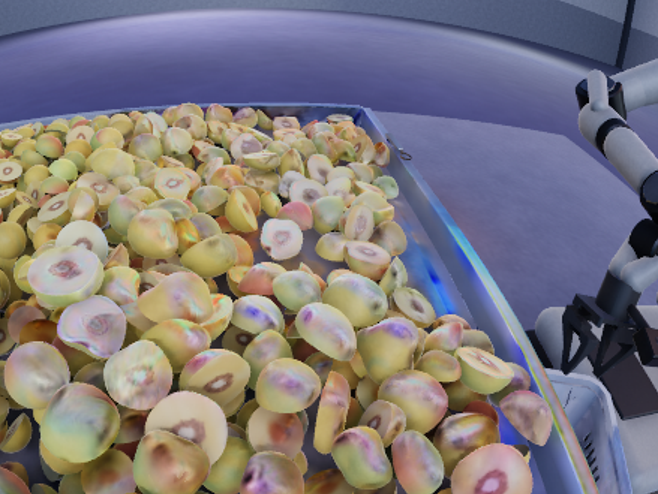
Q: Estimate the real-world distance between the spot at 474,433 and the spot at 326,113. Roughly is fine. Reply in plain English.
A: Straight line: 89 cm.
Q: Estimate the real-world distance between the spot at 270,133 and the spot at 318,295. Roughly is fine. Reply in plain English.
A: Straight line: 66 cm.
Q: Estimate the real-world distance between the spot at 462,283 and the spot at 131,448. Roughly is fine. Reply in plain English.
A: Straight line: 47 cm.
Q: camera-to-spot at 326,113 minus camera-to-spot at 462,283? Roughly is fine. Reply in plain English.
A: The spot at 326,113 is 48 cm farther back.
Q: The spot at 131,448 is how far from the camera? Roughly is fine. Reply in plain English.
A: 34 cm, roughly.
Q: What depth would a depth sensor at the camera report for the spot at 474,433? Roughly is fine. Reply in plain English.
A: 36 cm.
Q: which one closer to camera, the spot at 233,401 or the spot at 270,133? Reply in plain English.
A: The spot at 233,401 is in front.
